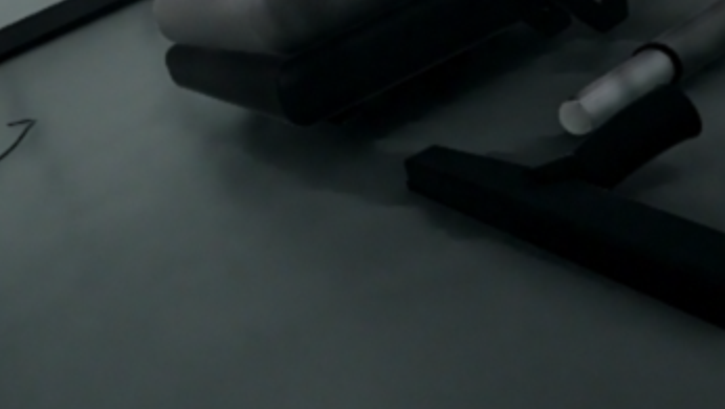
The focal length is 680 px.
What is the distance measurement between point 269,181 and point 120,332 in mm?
251

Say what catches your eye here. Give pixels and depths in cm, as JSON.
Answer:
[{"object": "black floor nozzle", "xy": [570, 202], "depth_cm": 43.5}]

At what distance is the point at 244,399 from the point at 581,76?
470mm

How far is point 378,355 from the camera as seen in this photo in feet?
1.32

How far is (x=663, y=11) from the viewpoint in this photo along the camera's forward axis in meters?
0.80

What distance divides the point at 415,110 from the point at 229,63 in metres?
0.21

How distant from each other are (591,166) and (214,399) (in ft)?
0.91

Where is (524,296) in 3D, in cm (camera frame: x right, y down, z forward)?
(8.8, 5.4, 41.9)

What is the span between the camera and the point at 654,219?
40.2 centimetres

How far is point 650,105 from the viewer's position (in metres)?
0.47

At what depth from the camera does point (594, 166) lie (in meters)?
0.47

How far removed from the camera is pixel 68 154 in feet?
3.67

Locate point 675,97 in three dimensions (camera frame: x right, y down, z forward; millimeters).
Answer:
(180, -63, 464)

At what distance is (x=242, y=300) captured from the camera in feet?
1.64

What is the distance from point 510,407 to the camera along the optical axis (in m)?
0.34
